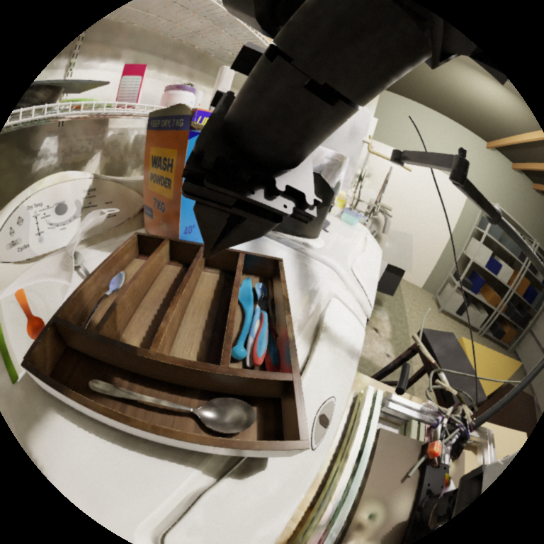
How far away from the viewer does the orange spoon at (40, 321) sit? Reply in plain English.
The camera is 159 mm from the orange spoon at (40, 321).

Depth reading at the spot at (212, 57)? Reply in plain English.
About 587 mm from the camera.

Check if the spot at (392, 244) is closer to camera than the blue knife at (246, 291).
No

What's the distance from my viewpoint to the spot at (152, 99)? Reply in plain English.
Its depth is about 521 mm.

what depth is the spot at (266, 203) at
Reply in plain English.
Depth: 105 mm.

